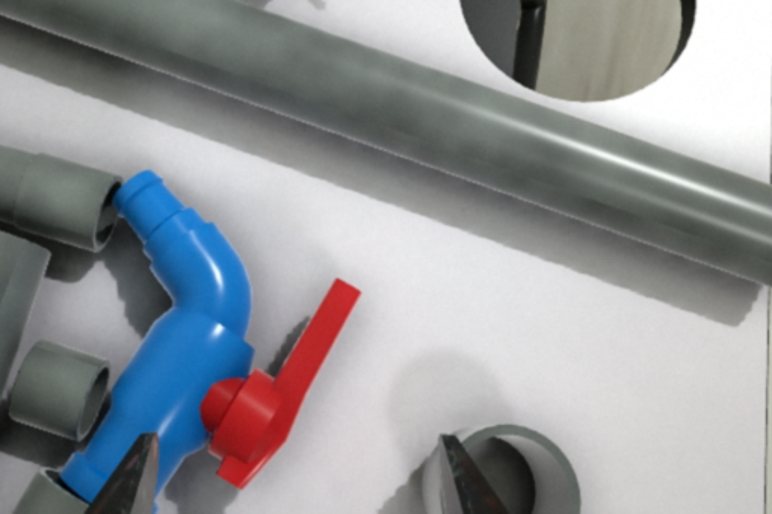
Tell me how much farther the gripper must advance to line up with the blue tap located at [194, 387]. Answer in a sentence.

Ignoring sideways offset, the blue tap located at [194, 387] is ahead of the fingertips along the tool axis by 58 mm.

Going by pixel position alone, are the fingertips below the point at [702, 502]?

No.

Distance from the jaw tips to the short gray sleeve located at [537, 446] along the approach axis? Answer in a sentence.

Depth-wise, along the approach, the short gray sleeve located at [537, 446] lies in front of the fingers by 50 mm.

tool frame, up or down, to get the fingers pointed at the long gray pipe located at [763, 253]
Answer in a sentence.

In the tool frame, the vertical direction toward the long gray pipe located at [763, 253] is down.

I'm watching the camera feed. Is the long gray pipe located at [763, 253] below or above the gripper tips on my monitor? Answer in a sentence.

The long gray pipe located at [763, 253] appears above the gripper tips in the image.

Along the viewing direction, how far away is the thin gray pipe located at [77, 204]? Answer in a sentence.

Measured from the camera, the thin gray pipe located at [77, 204] is 245 mm away.

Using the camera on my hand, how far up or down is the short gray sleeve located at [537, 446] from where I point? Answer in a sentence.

In the end effector frame, the vertical misalignment between the approach axis and the short gray sleeve located at [537, 446] is 46 mm down.

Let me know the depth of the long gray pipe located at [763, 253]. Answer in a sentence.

By my estimate, the long gray pipe located at [763, 253] is 241 mm from the camera.

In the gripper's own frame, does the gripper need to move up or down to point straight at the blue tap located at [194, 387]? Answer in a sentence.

For pointing at the blue tap located at [194, 387], the required vertical shift in gripper coordinates is down.

